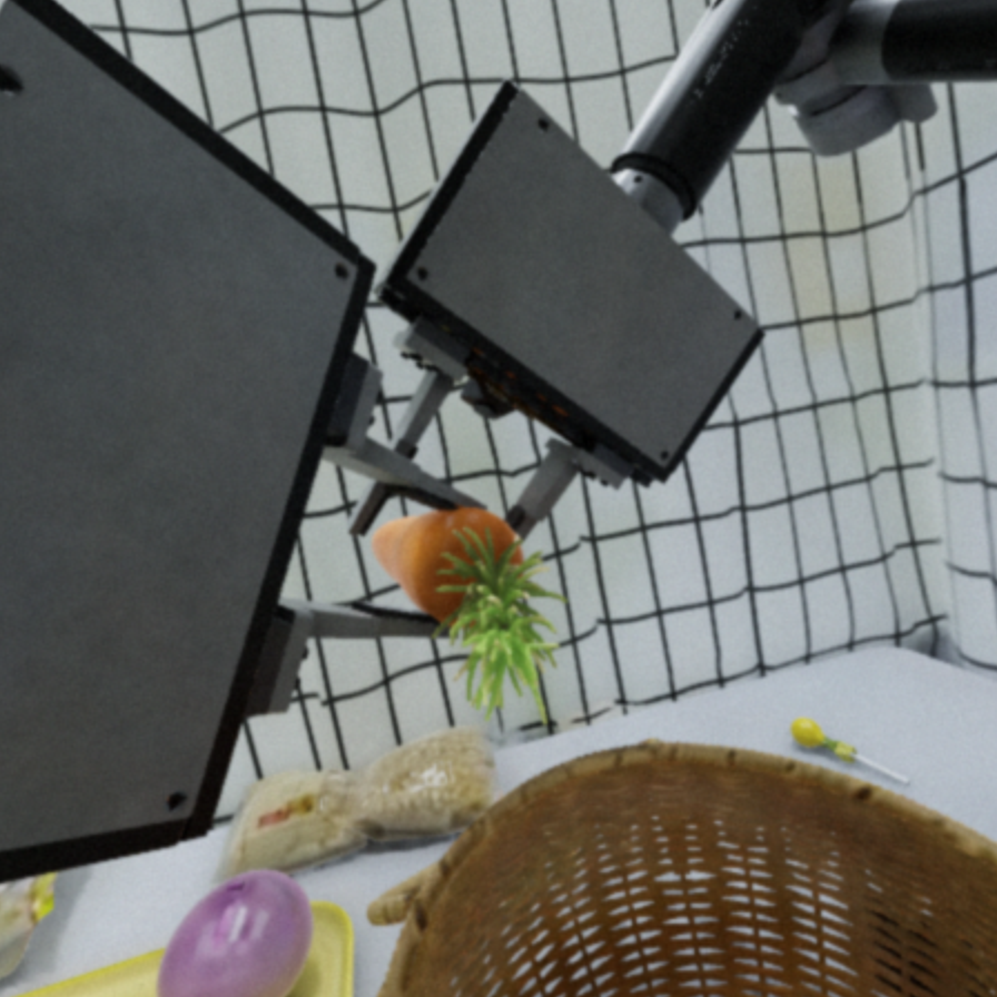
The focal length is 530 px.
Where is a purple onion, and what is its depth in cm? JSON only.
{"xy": [261, 911], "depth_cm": 29.4}
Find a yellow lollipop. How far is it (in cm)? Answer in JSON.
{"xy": [804, 733], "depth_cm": 42.9}
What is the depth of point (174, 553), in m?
0.113
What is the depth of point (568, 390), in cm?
21.9
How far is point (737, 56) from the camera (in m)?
0.206
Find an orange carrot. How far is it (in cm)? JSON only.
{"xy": [468, 548], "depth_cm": 18.3}
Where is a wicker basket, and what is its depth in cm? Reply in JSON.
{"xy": [911, 960], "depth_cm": 22.0}
